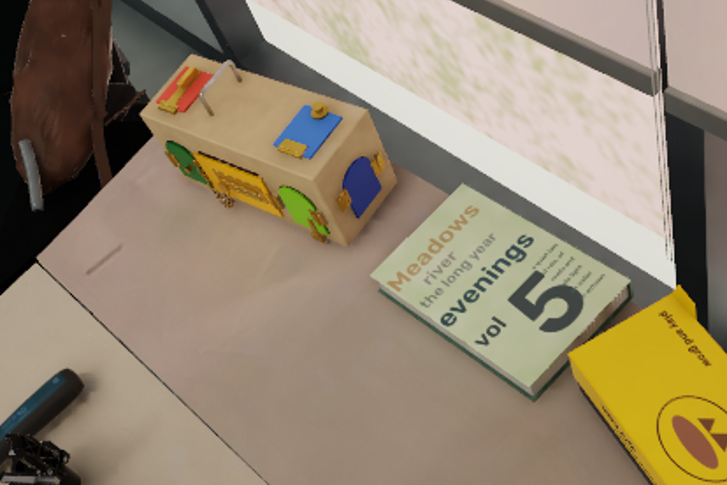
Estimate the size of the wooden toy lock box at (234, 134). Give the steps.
Actual size ≈ 33.2 cm
Endpoints: (149, 103), (389, 192)
Apparent size = √((389 − 149)² + (192 − 103)²) = 256 px
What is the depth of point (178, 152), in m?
1.30
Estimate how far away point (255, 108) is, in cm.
121.1
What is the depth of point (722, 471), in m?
0.86
